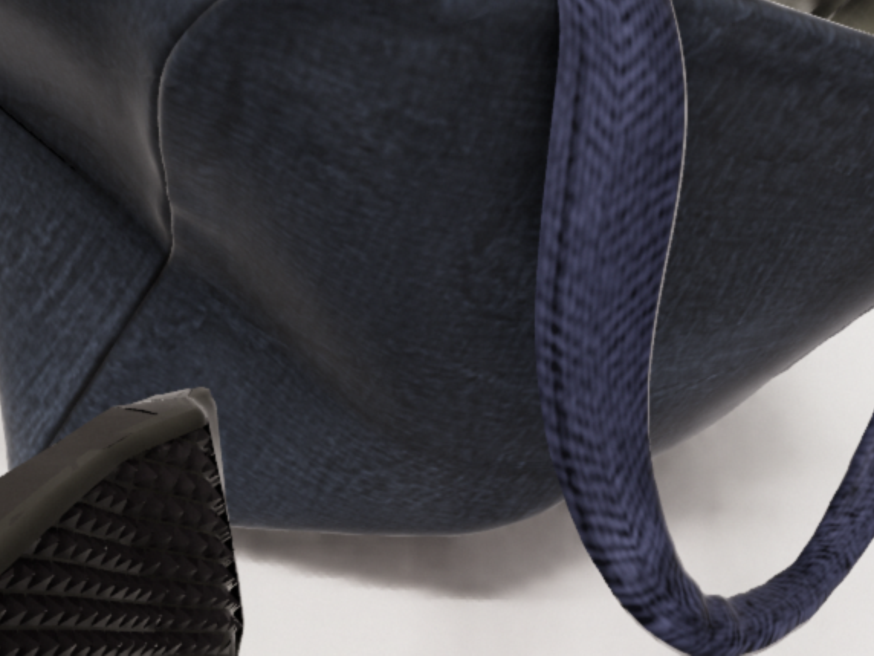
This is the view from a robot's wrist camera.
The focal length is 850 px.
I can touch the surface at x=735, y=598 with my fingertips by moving 2.8 centimetres right, 5.6 centimetres down and 4.8 centimetres forward.
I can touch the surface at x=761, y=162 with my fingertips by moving 3.6 centimetres right, 0.6 centimetres up and 9.0 centimetres forward.
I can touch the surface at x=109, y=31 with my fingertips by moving 6.2 centimetres left, 3.1 centimetres up and 5.9 centimetres forward.
